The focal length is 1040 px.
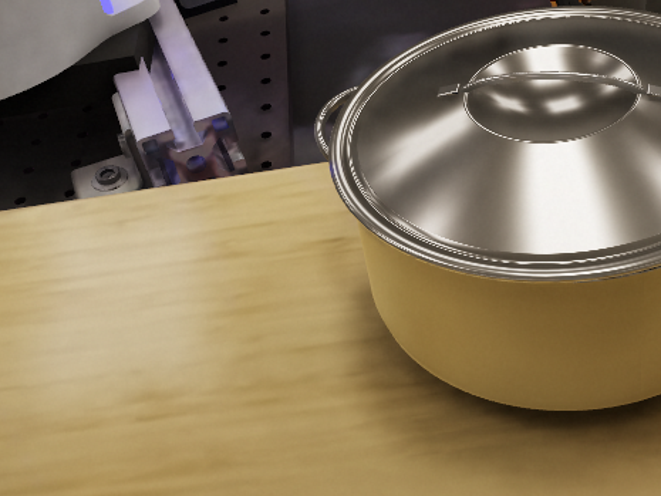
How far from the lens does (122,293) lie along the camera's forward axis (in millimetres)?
342

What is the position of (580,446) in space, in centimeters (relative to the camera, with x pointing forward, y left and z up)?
(26.5, -6.4, -5.1)

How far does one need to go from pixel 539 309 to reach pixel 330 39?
399mm

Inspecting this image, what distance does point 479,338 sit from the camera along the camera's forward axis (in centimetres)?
25.8

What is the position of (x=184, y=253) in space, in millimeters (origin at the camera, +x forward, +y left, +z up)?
(352, 49, -2)

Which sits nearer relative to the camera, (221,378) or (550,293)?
(550,293)

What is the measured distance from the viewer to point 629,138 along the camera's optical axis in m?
0.250

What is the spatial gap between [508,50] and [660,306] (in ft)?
0.283

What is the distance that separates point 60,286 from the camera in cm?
35.0

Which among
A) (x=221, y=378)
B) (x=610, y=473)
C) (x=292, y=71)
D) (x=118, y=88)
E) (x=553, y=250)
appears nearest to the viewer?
(x=553, y=250)

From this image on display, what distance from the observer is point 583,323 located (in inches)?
9.61

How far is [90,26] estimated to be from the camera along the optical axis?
0.513 m

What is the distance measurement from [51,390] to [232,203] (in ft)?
0.305

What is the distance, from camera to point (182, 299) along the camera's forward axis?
33.5 centimetres

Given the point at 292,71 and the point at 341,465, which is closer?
the point at 341,465

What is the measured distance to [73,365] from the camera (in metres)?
0.321

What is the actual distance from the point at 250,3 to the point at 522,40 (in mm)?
370
